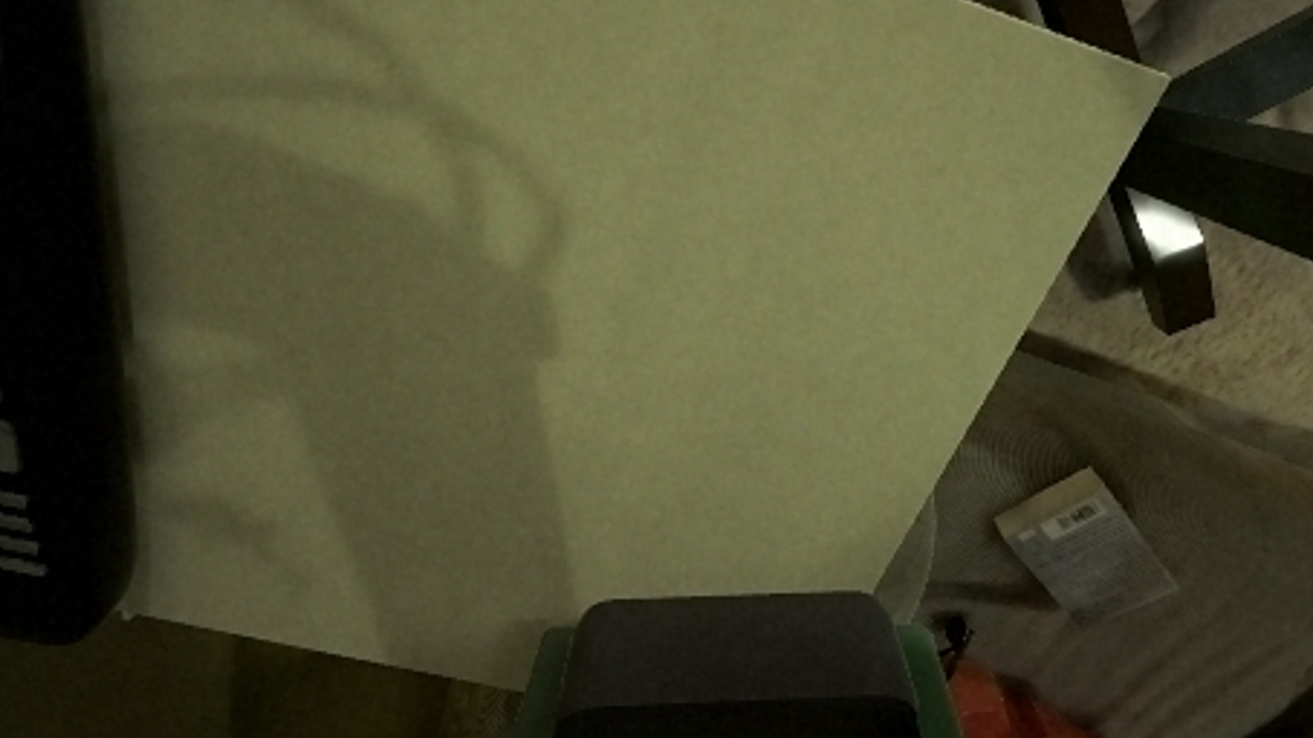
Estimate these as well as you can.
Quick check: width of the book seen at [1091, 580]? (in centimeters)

10.7 centimeters

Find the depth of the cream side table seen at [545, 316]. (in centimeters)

15.9 centimeters

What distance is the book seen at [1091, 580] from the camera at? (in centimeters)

60.9 centimeters

